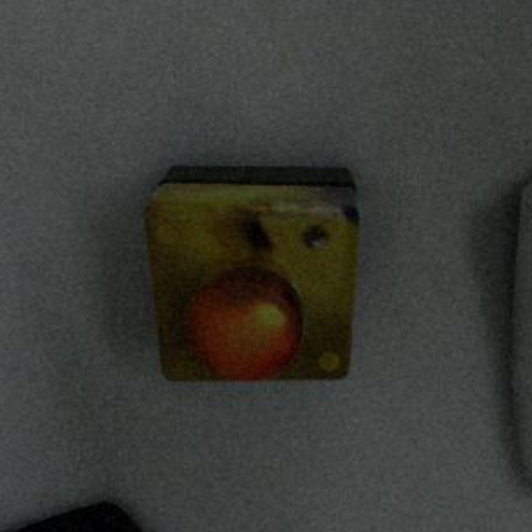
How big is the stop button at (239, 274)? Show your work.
Actual span ≈ 7.2 cm
Endpoints: (151, 274), (356, 274)
Apparent span = 356 - 151 = 205 px
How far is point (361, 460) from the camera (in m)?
0.327
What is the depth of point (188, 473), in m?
0.331
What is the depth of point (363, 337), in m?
0.297
